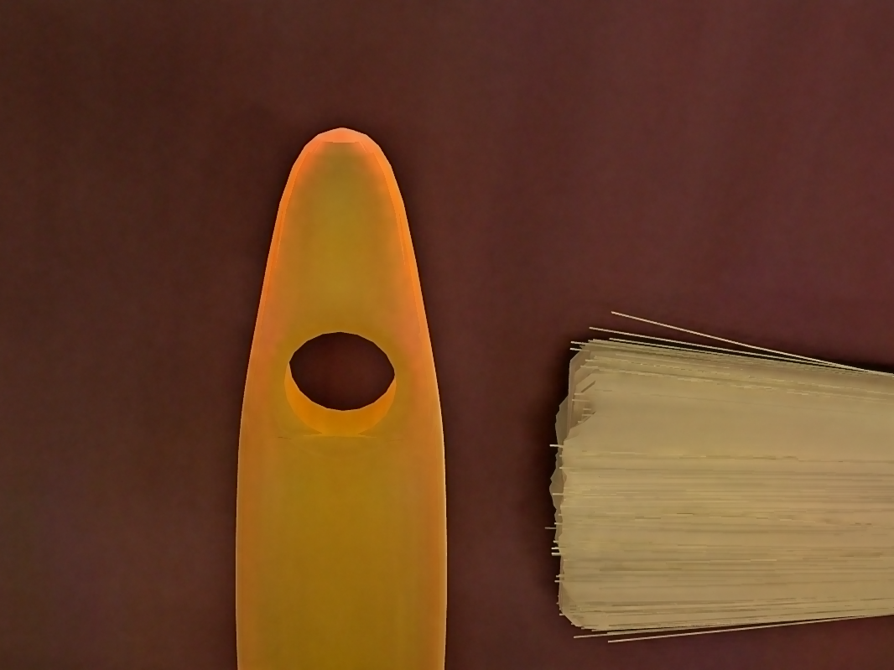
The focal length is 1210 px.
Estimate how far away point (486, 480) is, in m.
0.118
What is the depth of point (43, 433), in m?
0.115
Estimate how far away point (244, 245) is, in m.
0.108
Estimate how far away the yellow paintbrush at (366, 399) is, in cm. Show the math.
Real span ≈ 1.4 cm
Opposite edges: (243, 399), (439, 399)
Span in the image = 439 - 243 = 196 px
Distance = focal length · real span / span in the image = 1210 · 1.4 / 196 = 8.6 cm
